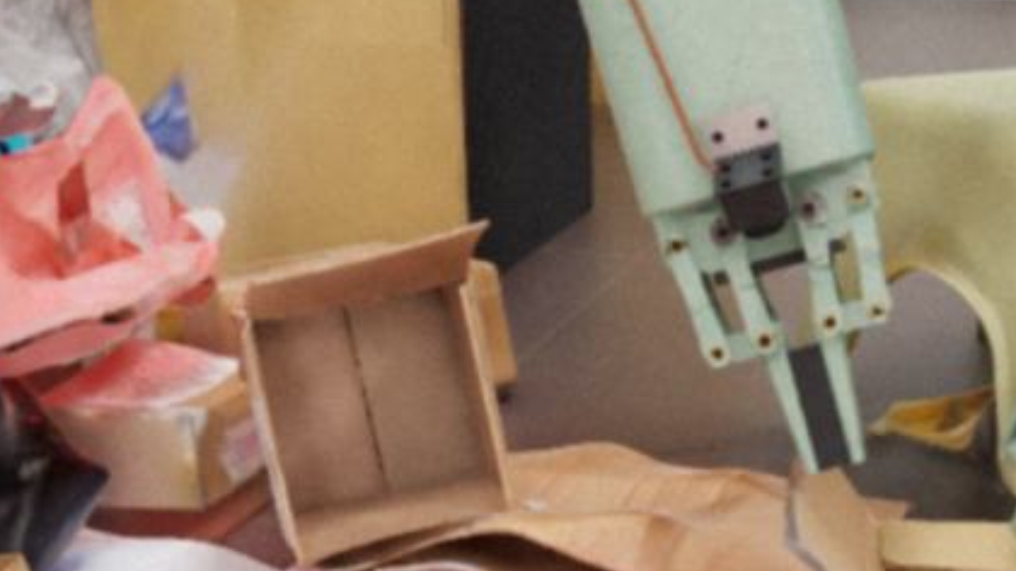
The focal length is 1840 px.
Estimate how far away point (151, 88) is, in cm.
145.5
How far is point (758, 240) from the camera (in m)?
0.726
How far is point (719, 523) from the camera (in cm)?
100.7
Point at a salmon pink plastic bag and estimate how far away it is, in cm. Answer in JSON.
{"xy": [35, 214], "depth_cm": 113.3}
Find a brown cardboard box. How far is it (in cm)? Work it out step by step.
Location: (320, 436)
Opposite edges: (353, 259), (421, 527)
Span in pixels = √((421 − 353)² + (527 − 259)²) = 276 px
Real span ≈ 14.9 cm
Distance from the camera = focal length × real span ÷ span in pixels = 1840 × 14.9 ÷ 276 = 99.3 cm
